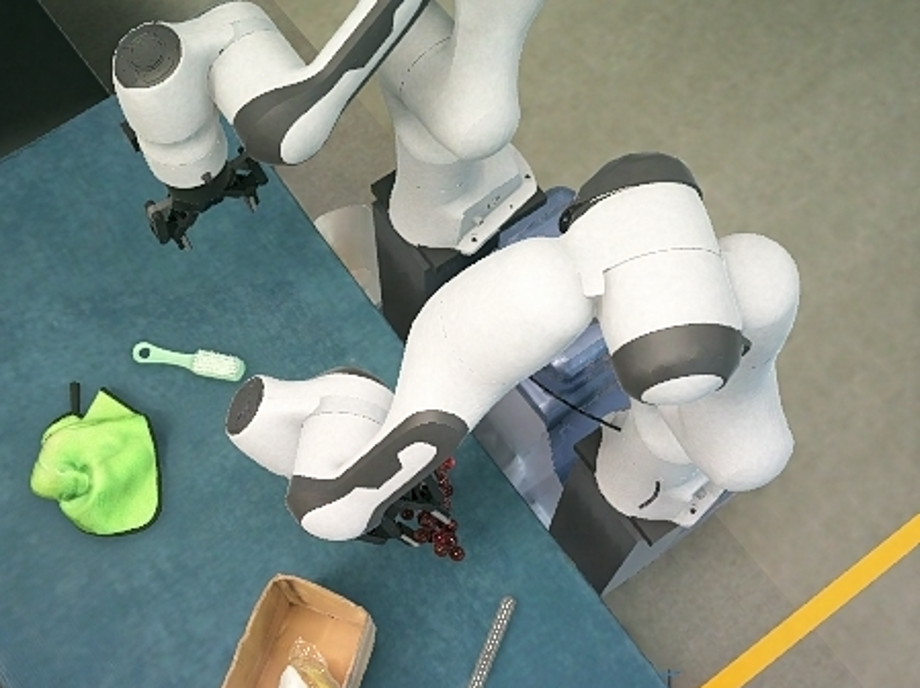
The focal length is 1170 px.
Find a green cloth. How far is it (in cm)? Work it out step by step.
Location: (121, 474)
Endpoints: (45, 434), (161, 494)
Span in the image = sqrt((161 - 45)**2 + (494 - 434)**2) = 131 px
Real span ~ 18.7 cm
Depth = focal length * real span / span in the image = 1170 * 18.7 / 131 = 167.0 cm
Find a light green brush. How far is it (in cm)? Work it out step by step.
Location: (226, 365)
Endpoints: (135, 348), (243, 371)
Span in the image = sqrt((243 - 135)**2 + (371 - 348)**2) = 110 px
Real span ~ 16.4 cm
Depth = focal length * real span / span in the image = 1170 * 16.4 / 110 = 174.4 cm
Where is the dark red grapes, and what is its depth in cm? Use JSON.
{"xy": [443, 535], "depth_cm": 146.9}
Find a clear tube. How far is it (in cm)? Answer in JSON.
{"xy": [494, 646], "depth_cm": 151.6}
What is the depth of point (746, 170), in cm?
262.3
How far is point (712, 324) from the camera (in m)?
0.92
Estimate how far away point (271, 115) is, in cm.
111.9
